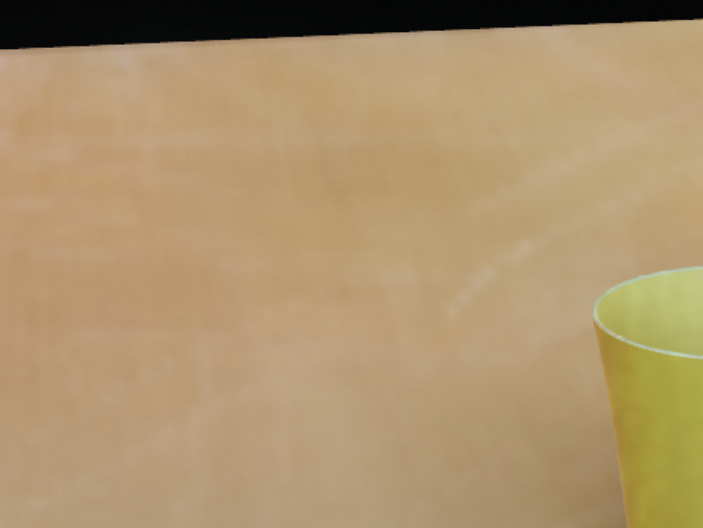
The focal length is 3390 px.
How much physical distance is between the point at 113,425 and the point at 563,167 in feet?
1.031

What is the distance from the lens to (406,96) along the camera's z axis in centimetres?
141.0

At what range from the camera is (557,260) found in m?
1.192

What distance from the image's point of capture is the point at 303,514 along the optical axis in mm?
971

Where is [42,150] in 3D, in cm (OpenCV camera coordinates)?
(-12.3, -4.5, 134.5)

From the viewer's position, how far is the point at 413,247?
3.973 feet

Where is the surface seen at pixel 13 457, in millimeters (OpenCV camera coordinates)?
(-102, 58, 1019)

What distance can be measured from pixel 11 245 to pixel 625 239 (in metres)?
0.221

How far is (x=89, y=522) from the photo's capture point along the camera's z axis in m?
0.969

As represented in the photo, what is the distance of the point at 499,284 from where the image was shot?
1.168m

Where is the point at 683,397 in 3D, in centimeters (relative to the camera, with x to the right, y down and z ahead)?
(8.3, 3.3, 85.3)

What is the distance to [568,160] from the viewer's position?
4.303 ft

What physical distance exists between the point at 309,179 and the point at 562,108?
5.45 inches

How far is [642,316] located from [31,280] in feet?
1.099

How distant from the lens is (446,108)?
4.559 ft

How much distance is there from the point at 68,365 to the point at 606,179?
274 mm

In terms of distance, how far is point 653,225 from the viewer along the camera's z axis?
1229 millimetres
